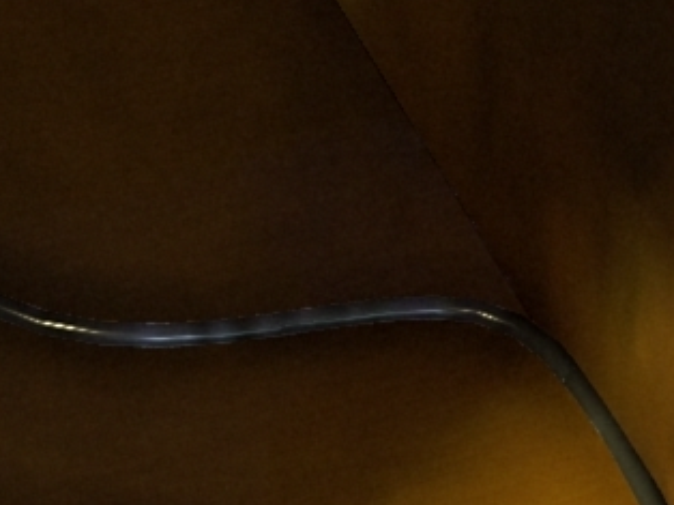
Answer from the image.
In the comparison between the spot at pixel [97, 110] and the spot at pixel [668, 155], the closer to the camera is the spot at pixel [668, 155].
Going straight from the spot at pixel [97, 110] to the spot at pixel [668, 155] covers 12.8cm.
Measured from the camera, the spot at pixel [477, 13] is 27.8cm away.
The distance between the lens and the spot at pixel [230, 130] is 32.2cm.
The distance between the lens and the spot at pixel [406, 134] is 32.1cm.
